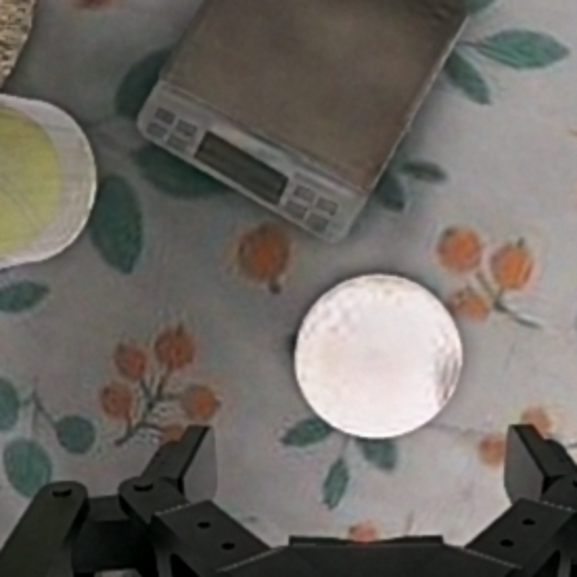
<question>I need to know if the spot at pixel [364, 423] is closer than 12 centimetres to the camera. Answer yes or no.</question>
<answer>No</answer>
<question>How far from the camera would you say the kitchen scale located at [260, 88] is? Answer in a sentence.</question>
<answer>I'd estimate 26.6 centimetres.</answer>
<question>Quick one: the spot at pixel [538, 435] or the spot at pixel [421, 291], which is farther out from the camera? Answer in a sentence.</question>
<answer>The more distant is the spot at pixel [421, 291].</answer>
<question>What depth would a depth sensor at the camera report for the white round lid located at [398, 348]? Tell me briefly.</question>
<answer>Depth: 29.1 centimetres.</answer>
